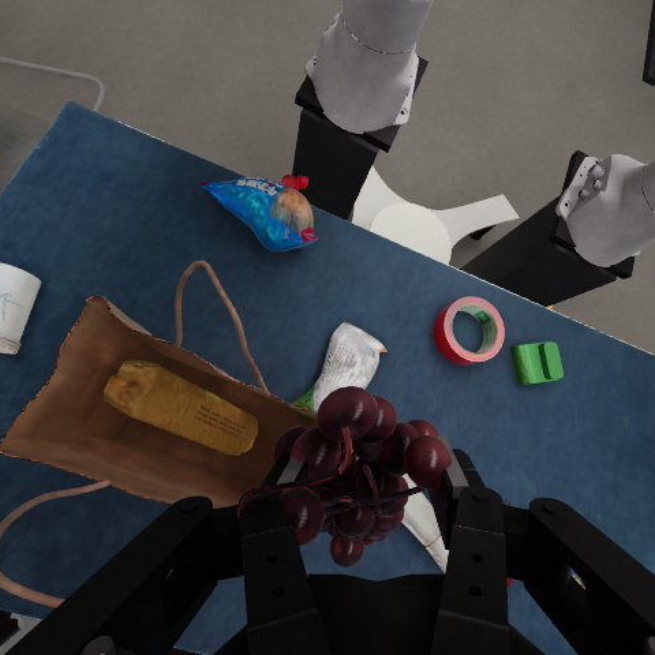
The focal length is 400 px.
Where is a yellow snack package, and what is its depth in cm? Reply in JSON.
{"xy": [212, 422], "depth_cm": 44.7}
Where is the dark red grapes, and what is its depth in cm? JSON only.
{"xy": [360, 513], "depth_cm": 15.9}
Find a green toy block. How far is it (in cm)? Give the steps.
Position in the image: (528, 360)
Opposite edges: (513, 366), (560, 359)
Size in the image = sqrt((560 - 513)^2 + (366 - 359)^2) = 48 px
True size ≈ 7.2 cm
Depth = focal length * true size / size in the image = 400 * 7.2 / 48 = 60.0 cm
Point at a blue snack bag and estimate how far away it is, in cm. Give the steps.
Position in the image: (264, 198)
Opposite edges: (246, 223), (284, 184)
Size in the image = sqrt((284 - 246)^2 + (223 - 184)^2) = 54 px
True size ≈ 7.2 cm
Depth = focal length * true size / size in the image = 400 * 7.2 / 54 = 53.3 cm
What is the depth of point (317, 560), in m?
0.52
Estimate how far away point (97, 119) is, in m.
0.57
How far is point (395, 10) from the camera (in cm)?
47.9
